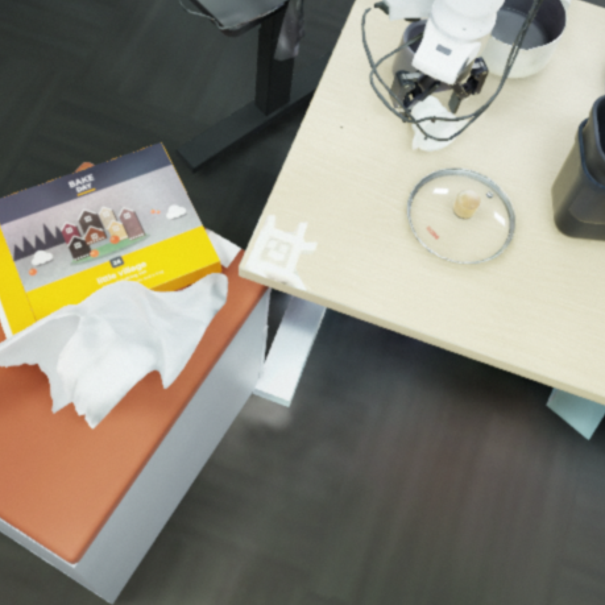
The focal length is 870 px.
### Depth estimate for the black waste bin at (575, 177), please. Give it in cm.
Roughly 122cm

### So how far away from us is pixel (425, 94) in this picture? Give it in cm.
Roughly 128cm

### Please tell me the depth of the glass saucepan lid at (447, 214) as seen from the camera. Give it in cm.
Roughly 129cm

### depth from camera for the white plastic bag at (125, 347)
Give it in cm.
Roughly 111cm

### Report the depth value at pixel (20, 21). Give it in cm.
Roughly 235cm

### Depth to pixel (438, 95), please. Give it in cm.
Roughly 142cm

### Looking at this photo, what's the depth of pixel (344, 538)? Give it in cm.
Roughly 185cm

